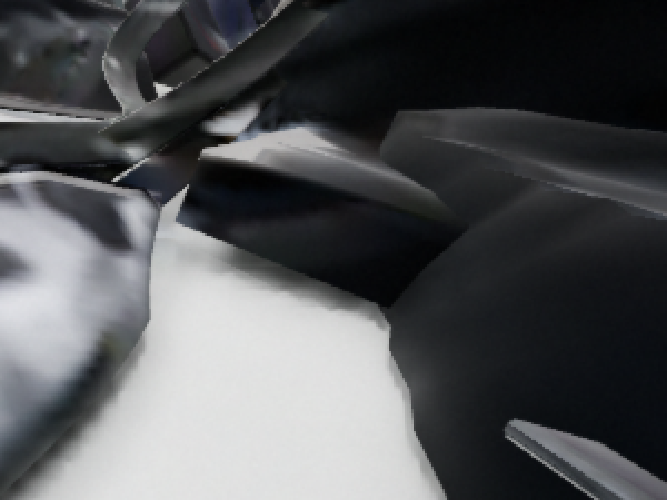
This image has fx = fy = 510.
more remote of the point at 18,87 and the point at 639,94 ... point at 18,87
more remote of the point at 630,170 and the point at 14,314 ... point at 630,170
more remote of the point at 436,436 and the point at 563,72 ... point at 563,72
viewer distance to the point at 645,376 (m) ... 0.091
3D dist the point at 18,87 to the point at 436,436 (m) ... 0.519
